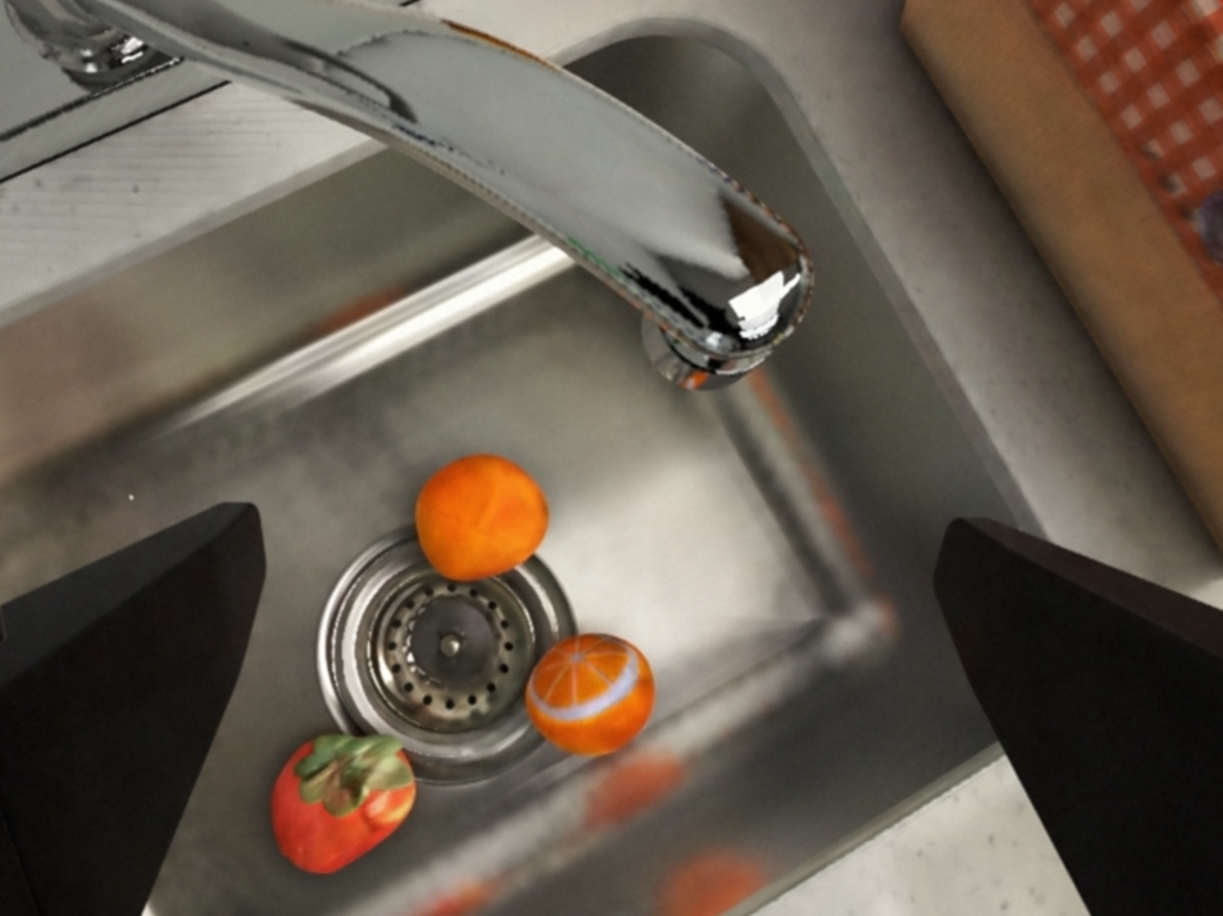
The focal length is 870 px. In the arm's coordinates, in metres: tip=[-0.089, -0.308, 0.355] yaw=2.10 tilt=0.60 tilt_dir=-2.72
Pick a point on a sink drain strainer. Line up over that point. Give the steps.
Sink drain strainer: at (416, 655)
Spot straight below the gripper: (489, 588)
Gap right in the picture: about -0.035 m
Gap up in the picture: about -0.034 m
Picture right, in the arm's axes = (cos(yaw), sin(yaw)) = (cos(2.10), sin(2.10)) = (-0.505, 0.863)
Picture up, in the arm's axes = (-sin(yaw), cos(yaw)) = (-0.863, -0.505)
Move = gap right * picture right + gap up * picture up = -0.035 * (-0.505, 0.863) + (-0.034) * (-0.863, -0.505) = (0.047, -0.013) m
Goal = tip + move = (-0.089, -0.308) + (0.047, -0.013) = (-0.042, -0.321) m
Distance to move = sqrt(0.047^2 + (-0.013)^2) = 0.049 m
Lined up before the move (within 0.02 m)? 0.049 >= 0.02, so no
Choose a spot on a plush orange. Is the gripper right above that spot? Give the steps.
Plush orange: at (481, 498)
Spot straight below the gripper: (489, 588)
Gap right in the picture: about -0.007 m
Gap up in the picture: about 0.036 m
Picture right, in the arm's axes = (cos(yaw), sin(yaw)) = (cos(2.10), sin(2.10)) = (-0.505, 0.863)
Picture up, in the arm's axes = (-sin(yaw), cos(yaw)) = (-0.863, -0.505)
Move = gap right * picture right + gap up * picture up = -0.007 * (-0.505, 0.863) + 0.036 * (-0.863, -0.505) = (-0.028, -0.024) m
Goal = tip + move = (-0.089, -0.308) + (-0.028, -0.024) = (-0.117, -0.332) m
Distance to move = sqrt((-0.028)^2 + (-0.024)^2) = 0.037 m
Lined up (within 0.02 m)? 0.037 >= 0.02, so no
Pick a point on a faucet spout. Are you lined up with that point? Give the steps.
Faucet spout: at (460, 92)
Spot straight below the gripper: (489, 588)
Gap right in the picture: about -0.019 m
Gap up in the picture: about 0.073 m
Picture right, in the arm's axes = (cos(yaw), sin(yaw)) = (cos(2.10), sin(2.10)) = (-0.505, 0.863)
Picture up, in the arm's axes = (-sin(yaw), cos(yaw)) = (-0.863, -0.505)
Move = gap right * picture right + gap up * picture up = -0.019 * (-0.505, 0.863) + 0.073 * (-0.863, -0.505) = (-0.053, -0.053) m
Goal = tip + move = (-0.089, -0.308) + (-0.053, -0.053) = (-0.142, -0.361) m
Distance to move = sqrt((-0.053)^2 + (-0.053)^2) = 0.075 m
Lined up (within 0.02 m)? 0.075 >= 0.02, so no
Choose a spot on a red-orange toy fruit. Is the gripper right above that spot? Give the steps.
Red-orange toy fruit: at (312, 819)
Spot straight below the gripper: (489, 588)
Gap right in the picture: about -0.074 m
Gap up in the picture: about -0.096 m
Picture right, in the arm's axes = (cos(yaw), sin(yaw)) = (cos(2.10), sin(2.10)) = (-0.505, 0.863)
Picture up, in the arm's axes = (-sin(yaw), cos(yaw)) = (-0.863, -0.505)
Move = gap right * picture right + gap up * picture up = -0.074 * (-0.505, 0.863) + (-0.096) * (-0.863, -0.505) = (0.120, -0.015) m
Goal = tip + move = (-0.089, -0.308) + (0.120, -0.015) = (0.031, -0.323) m
Distance to move = sqrt(0.120^2 + (-0.015)^2) = 0.121 m
Lined up (within 0.02 m)? 0.121 >= 0.02, so no
